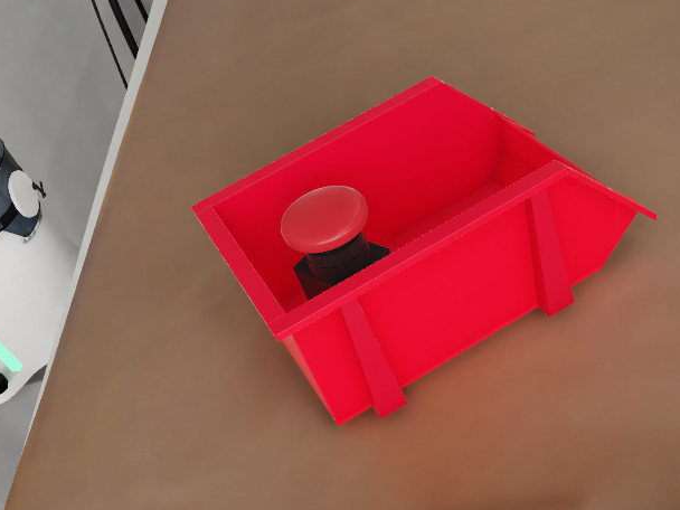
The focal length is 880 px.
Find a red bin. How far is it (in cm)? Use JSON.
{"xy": [421, 151], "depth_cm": 45.4}
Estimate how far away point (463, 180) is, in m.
0.475
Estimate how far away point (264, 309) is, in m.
0.354
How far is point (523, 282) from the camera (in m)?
0.399
